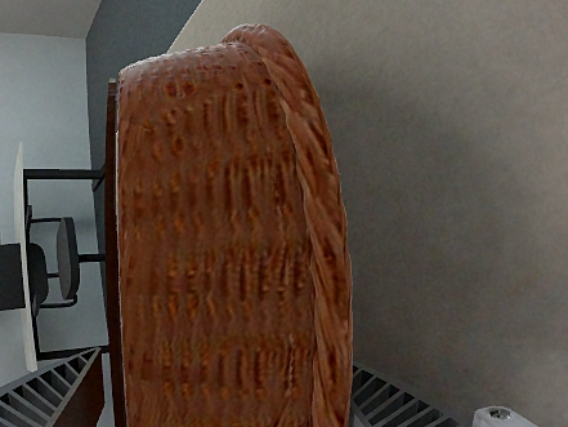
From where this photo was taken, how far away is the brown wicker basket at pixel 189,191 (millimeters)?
122 millimeters.
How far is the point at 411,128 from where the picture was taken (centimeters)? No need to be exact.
The point at 411,128 sits about 18 centimeters away.
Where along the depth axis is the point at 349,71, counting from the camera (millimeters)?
Maybe 208 millimeters.
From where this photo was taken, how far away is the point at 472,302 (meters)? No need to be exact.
It's roughly 0.16 meters from the lens.
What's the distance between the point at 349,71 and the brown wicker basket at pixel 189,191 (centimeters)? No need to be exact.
~12 centimeters
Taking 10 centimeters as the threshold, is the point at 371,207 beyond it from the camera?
yes
